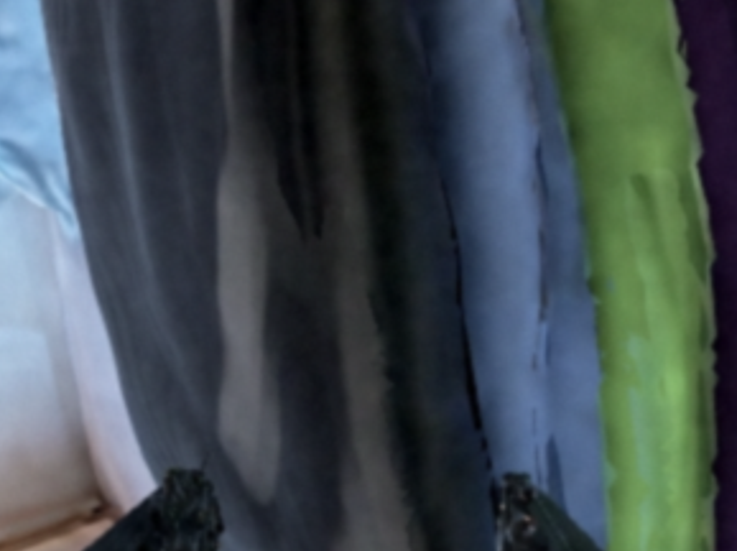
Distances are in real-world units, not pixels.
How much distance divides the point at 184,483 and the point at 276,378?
0.263 feet

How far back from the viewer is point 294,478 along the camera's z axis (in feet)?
0.577

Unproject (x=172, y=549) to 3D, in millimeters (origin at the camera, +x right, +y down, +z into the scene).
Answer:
(-22, 30, 77)

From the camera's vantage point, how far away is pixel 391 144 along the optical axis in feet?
0.444

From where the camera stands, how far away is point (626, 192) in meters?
0.137

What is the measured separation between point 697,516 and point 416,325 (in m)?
0.074

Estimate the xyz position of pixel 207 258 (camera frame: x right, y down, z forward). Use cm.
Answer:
(-3.9, -0.4, 18.0)

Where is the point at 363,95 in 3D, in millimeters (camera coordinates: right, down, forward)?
(-1, -32, 133)

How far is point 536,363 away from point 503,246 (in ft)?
0.079

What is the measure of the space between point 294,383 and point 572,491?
0.065 metres

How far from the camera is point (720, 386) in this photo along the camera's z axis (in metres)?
0.141

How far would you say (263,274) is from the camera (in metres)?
0.155

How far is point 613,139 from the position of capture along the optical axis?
0.137 m

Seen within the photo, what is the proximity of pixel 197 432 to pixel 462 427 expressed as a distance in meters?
0.112

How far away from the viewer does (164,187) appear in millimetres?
198

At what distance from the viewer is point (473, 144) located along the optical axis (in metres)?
0.144

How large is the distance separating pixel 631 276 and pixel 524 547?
0.231 feet

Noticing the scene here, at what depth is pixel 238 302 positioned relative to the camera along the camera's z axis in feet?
0.559
